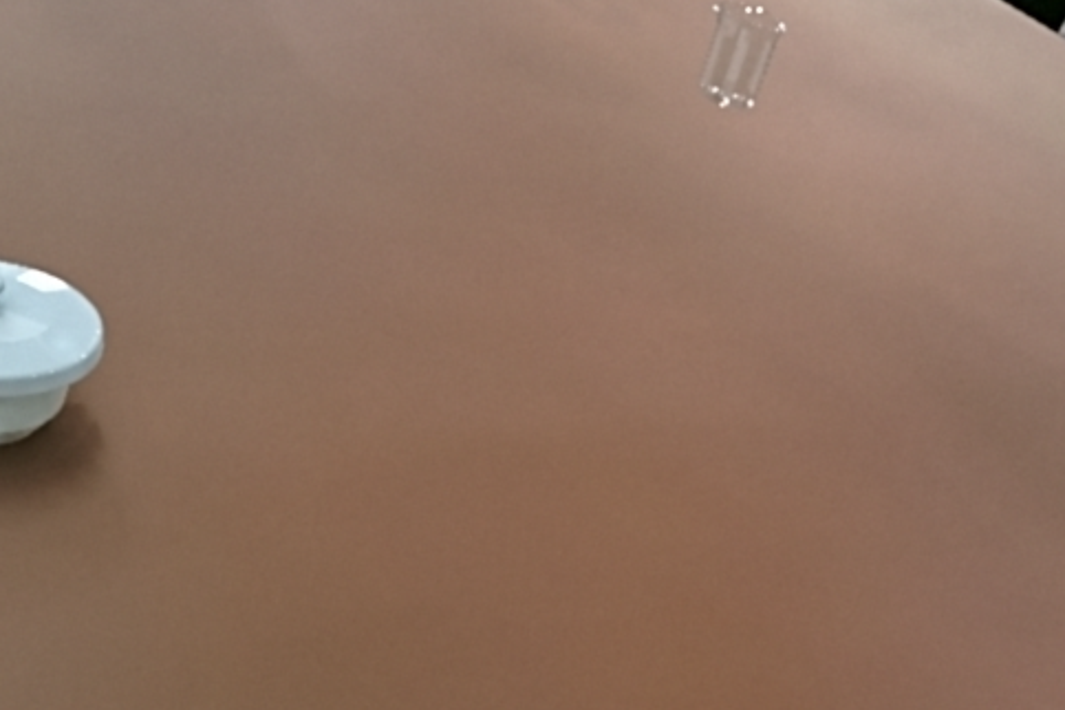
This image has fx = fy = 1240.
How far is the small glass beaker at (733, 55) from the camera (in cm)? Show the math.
Actual span ≈ 6.0 cm
Endpoints: (713, 103), (755, 7)
Span in pixels = √((755 − 713)² + (103 − 7)²) = 105 px
Depth = focal length × actual span ÷ span in pixels = 1240 × 6.0 ÷ 105 = 70.9 cm
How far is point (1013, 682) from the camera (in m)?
0.356
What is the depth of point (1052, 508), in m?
0.448
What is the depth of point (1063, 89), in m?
1.049
